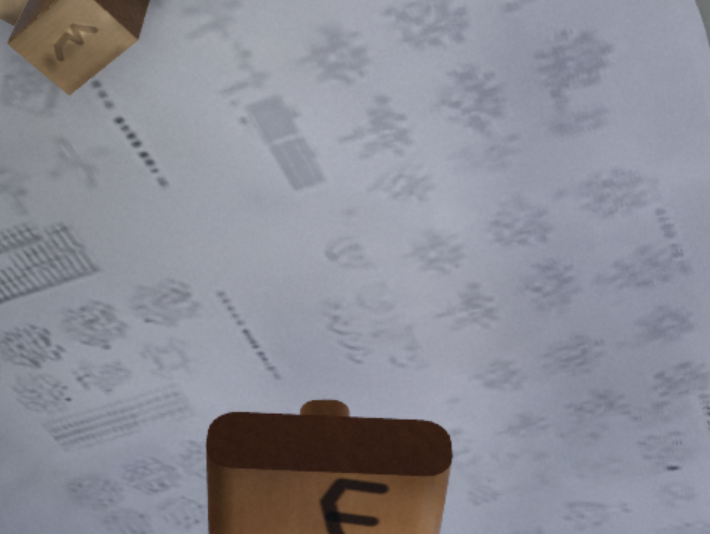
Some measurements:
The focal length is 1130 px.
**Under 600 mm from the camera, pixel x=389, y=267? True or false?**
True.

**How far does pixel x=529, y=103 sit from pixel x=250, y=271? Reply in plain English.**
Best guess: 99 mm.

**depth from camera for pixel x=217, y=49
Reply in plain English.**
I'd estimate 287 mm.

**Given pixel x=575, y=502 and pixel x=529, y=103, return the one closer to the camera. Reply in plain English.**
That's pixel x=529, y=103.

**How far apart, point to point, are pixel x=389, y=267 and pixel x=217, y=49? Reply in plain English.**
Close to 88 mm.

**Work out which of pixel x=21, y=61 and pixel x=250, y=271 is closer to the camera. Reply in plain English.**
Should be pixel x=21, y=61.

